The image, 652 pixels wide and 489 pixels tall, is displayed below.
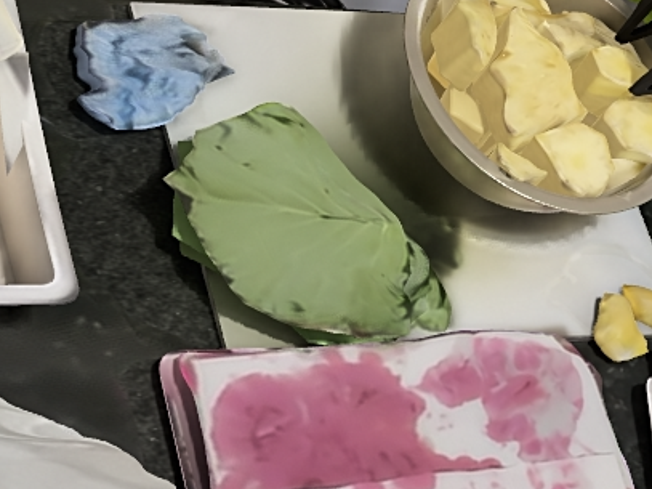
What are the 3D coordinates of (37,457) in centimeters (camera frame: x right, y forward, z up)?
(-19.8, 103.5, -14.7)

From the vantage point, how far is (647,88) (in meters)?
1.42

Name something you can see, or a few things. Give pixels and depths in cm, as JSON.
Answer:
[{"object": "collard leaf", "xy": [284, 170], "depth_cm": 136.2}]

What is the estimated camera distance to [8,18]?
1.29m

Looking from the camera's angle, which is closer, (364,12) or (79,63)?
(79,63)

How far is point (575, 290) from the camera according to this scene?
1474mm

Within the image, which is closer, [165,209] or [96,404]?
[96,404]

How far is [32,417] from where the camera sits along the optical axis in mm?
1083

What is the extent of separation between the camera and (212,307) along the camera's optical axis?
4.342 feet

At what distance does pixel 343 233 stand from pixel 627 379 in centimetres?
31.8

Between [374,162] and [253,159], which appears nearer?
[253,159]

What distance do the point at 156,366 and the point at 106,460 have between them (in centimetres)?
23.1

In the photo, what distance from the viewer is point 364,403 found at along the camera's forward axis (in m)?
1.31

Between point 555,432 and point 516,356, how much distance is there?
2.99 inches

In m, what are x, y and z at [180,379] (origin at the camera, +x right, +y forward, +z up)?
(-0.123, 1.275, -0.114)

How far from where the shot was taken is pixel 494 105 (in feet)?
4.65

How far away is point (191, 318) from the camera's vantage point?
1313 millimetres

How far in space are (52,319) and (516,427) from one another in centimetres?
42.2
